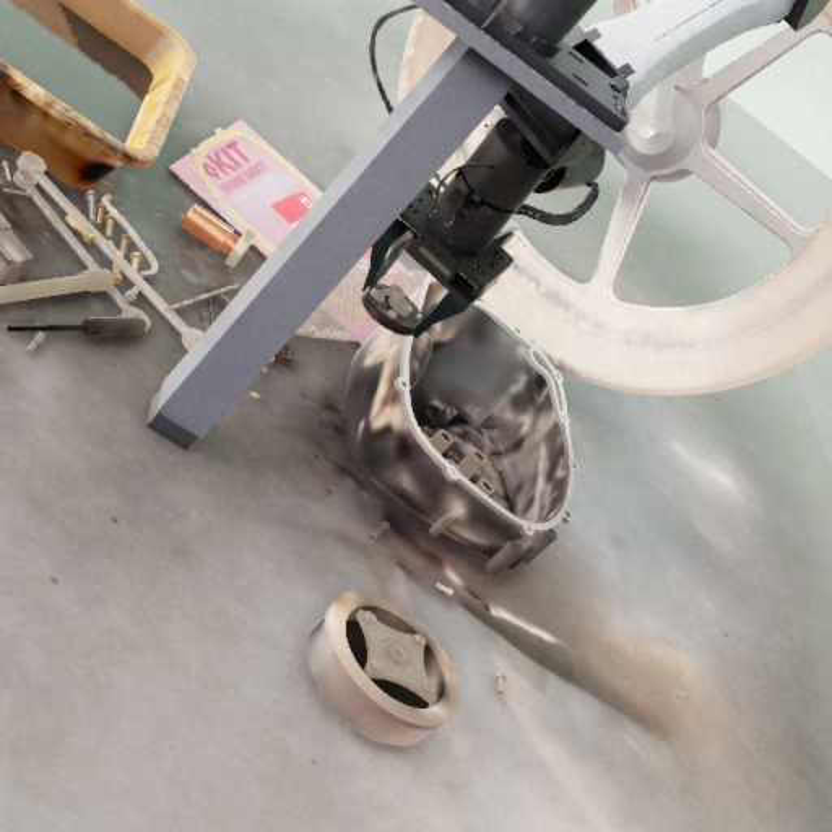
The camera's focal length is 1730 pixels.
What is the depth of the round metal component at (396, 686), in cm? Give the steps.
True size ≈ 11.6 cm
Endpoints: (325, 615), (437, 727)
Size in the image = sqrt((437 - 325)^2 + (727 - 615)^2) = 158 px
Depth = focal length * true size / size in the image = 1730 * 11.6 / 158 = 127.0 cm
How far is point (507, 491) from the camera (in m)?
1.66
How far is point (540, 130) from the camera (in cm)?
135.2
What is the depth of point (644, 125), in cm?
170.8
